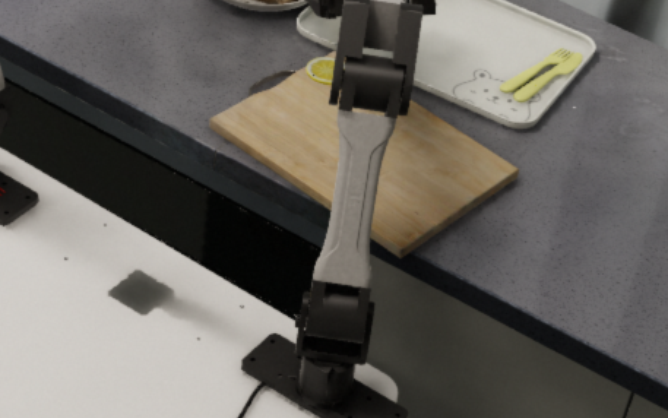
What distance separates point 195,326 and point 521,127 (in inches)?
20.75

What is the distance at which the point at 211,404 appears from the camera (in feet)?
6.58

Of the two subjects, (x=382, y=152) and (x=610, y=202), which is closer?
(x=382, y=152)

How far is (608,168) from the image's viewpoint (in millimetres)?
2271

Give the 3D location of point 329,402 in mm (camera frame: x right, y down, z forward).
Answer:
(-5, 223, 1999)

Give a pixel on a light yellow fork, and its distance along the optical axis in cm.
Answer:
[513, 86], 235.9 cm

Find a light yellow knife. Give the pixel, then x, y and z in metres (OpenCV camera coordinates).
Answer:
(572, 62), at (0.335, -0.207, 2.430)

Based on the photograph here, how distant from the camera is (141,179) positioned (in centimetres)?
233.1

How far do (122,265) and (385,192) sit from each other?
34.1 centimetres

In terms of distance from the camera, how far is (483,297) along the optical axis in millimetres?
2069

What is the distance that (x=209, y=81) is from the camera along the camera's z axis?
2304 millimetres

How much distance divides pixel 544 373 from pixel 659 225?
25.9 centimetres

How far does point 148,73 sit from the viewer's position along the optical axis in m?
2.30

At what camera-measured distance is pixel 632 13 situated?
100.48 inches

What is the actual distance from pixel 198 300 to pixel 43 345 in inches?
7.99

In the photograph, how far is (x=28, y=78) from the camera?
236.2 cm

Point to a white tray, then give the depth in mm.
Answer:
[487,51], 2431 mm

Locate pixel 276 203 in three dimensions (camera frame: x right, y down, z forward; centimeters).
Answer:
(-7.2, -0.6, 218.5)

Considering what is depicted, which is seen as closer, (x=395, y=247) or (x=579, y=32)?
(x=395, y=247)

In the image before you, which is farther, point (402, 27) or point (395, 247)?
point (395, 247)
